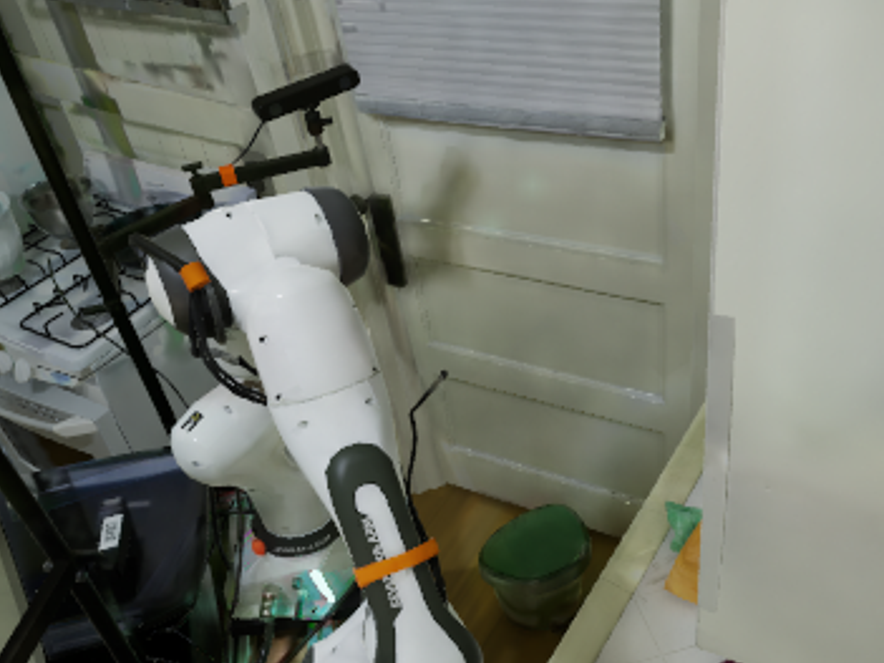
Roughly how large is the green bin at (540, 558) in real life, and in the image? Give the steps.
Physical size ≈ 29.2 cm
Edge pixels: (513, 518), (571, 614)
Size in pixels = √((571 - 513)² + (614 - 518)²) = 112 px
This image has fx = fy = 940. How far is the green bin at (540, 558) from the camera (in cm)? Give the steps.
Distance = focal length × physical size / size in pixels = 940 × 29.2 / 112 = 245.1 cm
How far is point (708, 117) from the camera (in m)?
1.508
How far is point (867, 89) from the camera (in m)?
0.471
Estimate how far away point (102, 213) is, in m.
2.324
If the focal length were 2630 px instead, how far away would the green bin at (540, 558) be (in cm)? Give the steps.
Distance = focal length × physical size / size in pixels = 2630 × 29.2 / 112 = 685.7 cm
